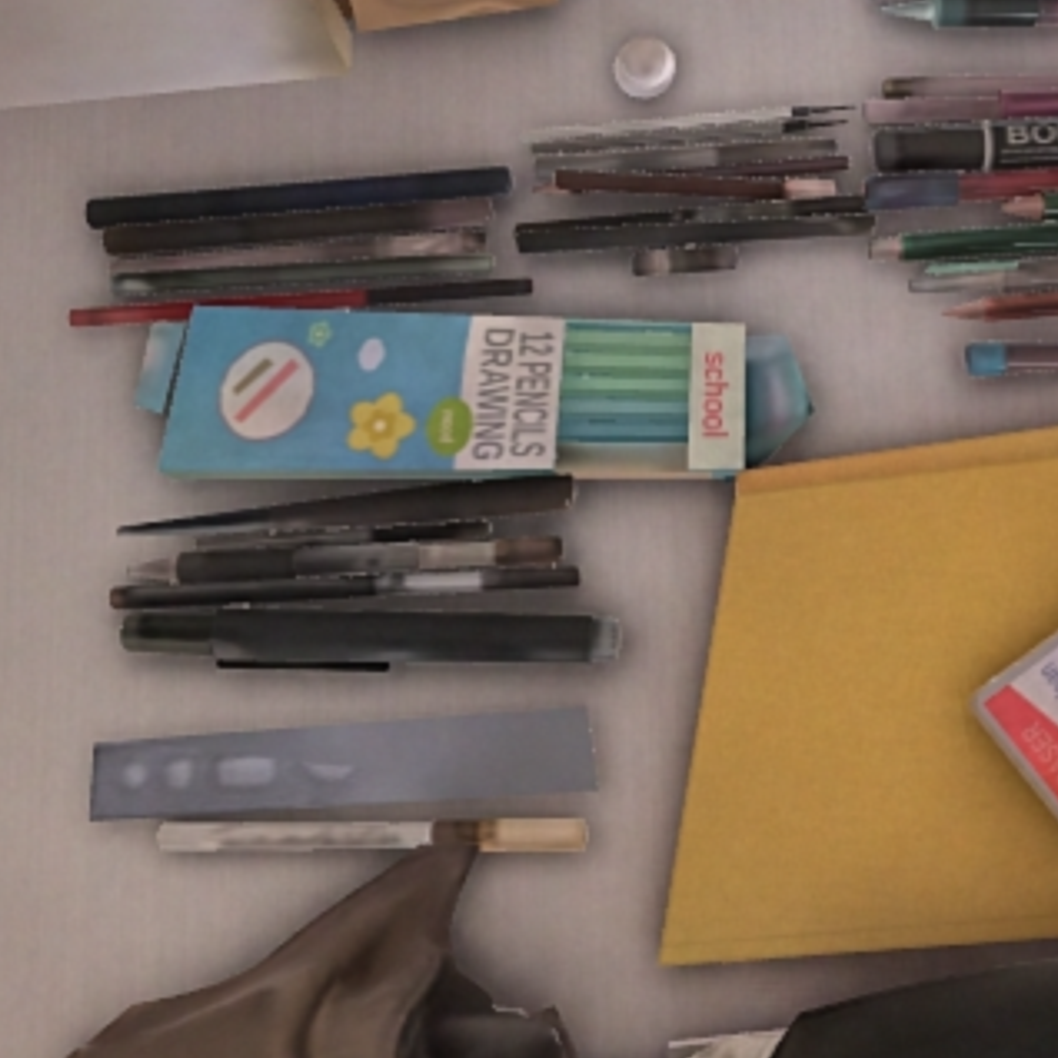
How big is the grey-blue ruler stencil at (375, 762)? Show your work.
True span ≈ 15.7 cm
Edges: (93, 781), (591, 748)
Span in pixels = √((591 - 93)² + (781 - 748)²) = 499 px
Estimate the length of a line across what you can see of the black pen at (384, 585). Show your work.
True span ≈ 15.0 cm
Edges: (110, 598), (581, 577)
Span in pixels = √((581 - 110)² + (598 - 577)²) = 471 px
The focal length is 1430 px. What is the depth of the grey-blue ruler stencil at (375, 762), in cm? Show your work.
Depth = focal length · true span / span in pixels = 1430 · 15.7 / 499 = 45.0 cm
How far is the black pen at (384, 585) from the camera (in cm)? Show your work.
Depth = focal length · true span / span in pixels = 1430 · 15.0 / 471 = 45.5 cm
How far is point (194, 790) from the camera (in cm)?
44.4
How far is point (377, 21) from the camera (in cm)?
47.3
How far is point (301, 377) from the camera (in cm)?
44.8
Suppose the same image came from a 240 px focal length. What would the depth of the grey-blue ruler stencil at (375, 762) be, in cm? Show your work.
Depth = focal length · true span / span in pixels = 240 · 15.7 / 499 = 7.6 cm
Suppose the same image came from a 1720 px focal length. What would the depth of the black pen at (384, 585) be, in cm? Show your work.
Depth = focal length · true span / span in pixels = 1720 · 15.0 / 471 = 54.8 cm
